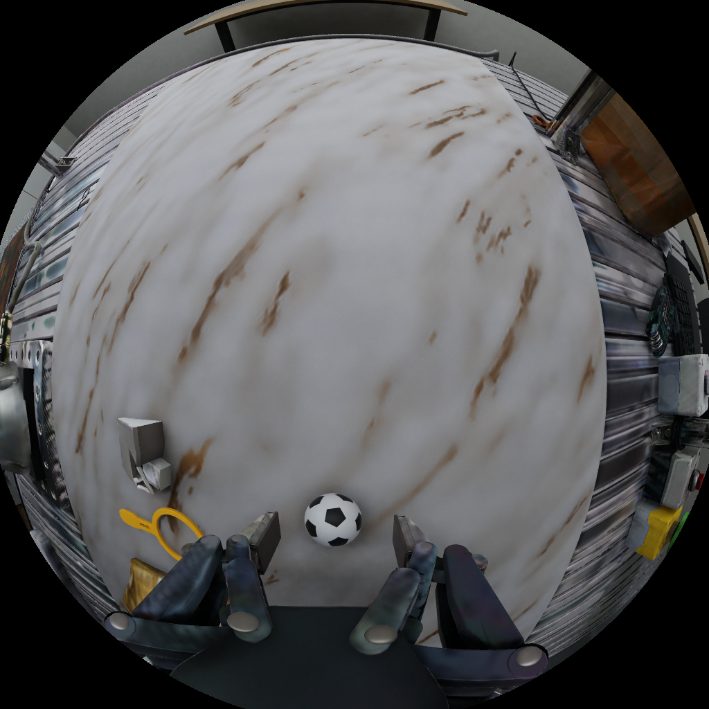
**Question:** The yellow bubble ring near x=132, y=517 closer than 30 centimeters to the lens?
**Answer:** yep

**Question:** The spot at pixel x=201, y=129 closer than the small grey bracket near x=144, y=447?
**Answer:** nope

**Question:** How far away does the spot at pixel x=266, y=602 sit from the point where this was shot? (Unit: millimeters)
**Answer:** The estimated depth of the spot at pixel x=266, y=602 from the camera is 62 millimeters.

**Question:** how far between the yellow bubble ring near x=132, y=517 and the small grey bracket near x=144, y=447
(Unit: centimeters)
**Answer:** The estimated distance from the small grey bracket near x=144, y=447 to the yellow bubble ring near x=132, y=517 is 10.8 centimeters.

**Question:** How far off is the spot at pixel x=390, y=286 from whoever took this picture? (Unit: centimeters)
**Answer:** From where the picture was taken, the spot at pixel x=390, y=286 is about 15.8 centimeters away.

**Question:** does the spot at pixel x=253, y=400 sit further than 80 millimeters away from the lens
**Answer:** yep

